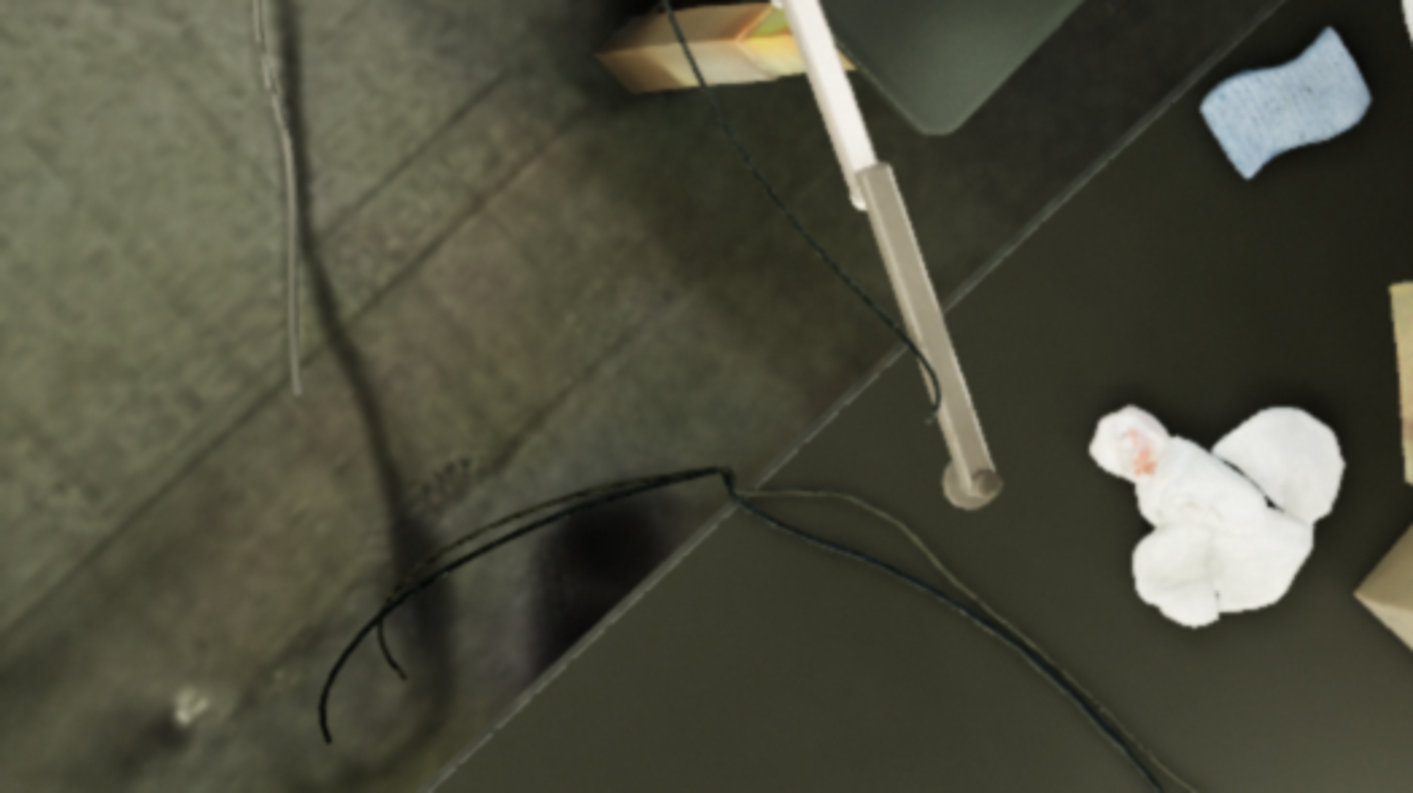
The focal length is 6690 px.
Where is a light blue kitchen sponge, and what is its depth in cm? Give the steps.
Location: (1266, 103)
Edges: (1217, 139), (1357, 67)
Span in the image = sqrt((1357 - 1217)^2 + (139 - 67)^2) = 157 px
Actual span: about 11.8 cm
Depth = focal length * actual span / span in the image = 6690 * 11.8 / 157 = 502.8 cm
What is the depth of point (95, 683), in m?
5.400
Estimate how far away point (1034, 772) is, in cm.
483.9
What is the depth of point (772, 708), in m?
4.790
